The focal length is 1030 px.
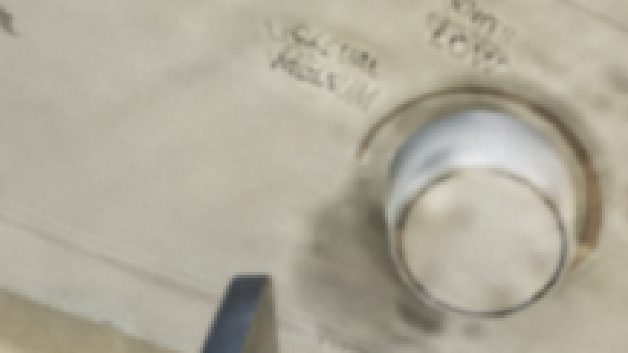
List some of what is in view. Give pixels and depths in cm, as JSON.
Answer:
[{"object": "dryer control knob", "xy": [473, 250], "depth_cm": 18.9}]

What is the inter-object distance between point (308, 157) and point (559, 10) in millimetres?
57

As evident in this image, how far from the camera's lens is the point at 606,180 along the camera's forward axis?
199mm

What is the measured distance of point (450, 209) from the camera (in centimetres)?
18.6

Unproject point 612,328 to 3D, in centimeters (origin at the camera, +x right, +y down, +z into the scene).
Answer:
(6.3, 3.3, 21.4)

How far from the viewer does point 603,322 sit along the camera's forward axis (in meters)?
0.214

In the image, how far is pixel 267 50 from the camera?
19.7 cm

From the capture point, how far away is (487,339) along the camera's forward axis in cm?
22.0

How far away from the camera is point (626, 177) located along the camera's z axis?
0.648 feet

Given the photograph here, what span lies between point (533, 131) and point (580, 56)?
0.017 metres

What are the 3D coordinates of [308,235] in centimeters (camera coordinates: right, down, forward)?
(-0.1, 1.2, 21.4)

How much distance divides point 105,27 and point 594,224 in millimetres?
102

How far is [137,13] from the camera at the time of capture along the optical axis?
7.78 inches

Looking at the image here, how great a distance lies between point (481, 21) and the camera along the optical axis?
188 mm
